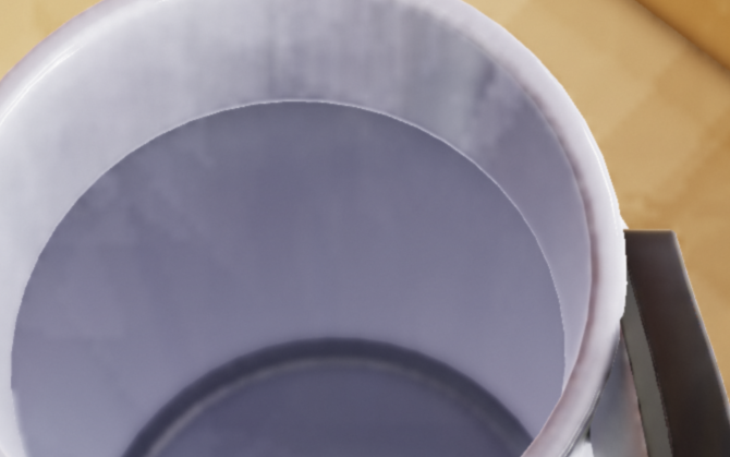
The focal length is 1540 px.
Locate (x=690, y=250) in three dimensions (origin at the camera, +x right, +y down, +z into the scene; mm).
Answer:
(87, 6, 410)

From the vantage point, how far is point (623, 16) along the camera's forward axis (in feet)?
1.424

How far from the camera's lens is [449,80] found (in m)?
0.148

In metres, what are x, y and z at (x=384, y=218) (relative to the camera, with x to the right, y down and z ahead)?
(0.003, -0.001, 0.222)

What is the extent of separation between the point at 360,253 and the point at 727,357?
19.3 centimetres

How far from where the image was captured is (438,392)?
27.0 centimetres

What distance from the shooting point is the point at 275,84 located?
0.521 feet

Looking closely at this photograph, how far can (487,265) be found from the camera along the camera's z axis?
0.221 m

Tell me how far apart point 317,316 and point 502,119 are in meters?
0.121

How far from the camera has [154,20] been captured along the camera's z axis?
14.2 cm

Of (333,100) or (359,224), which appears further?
(359,224)

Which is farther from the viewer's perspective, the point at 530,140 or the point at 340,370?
the point at 340,370

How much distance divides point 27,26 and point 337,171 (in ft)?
0.777

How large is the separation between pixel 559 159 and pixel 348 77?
29 millimetres

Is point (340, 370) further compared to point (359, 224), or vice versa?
point (340, 370)

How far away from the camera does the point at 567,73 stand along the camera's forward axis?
42.7 centimetres

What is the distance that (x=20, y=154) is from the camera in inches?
5.57

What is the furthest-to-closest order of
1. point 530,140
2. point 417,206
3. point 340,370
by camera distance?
point 340,370 → point 417,206 → point 530,140

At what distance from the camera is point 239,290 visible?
0.244m

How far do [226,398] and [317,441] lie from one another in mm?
18

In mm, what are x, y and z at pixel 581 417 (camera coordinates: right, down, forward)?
(17, 15, 123)

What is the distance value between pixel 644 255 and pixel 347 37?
0.037 metres

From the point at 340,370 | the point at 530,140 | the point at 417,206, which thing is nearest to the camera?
the point at 530,140
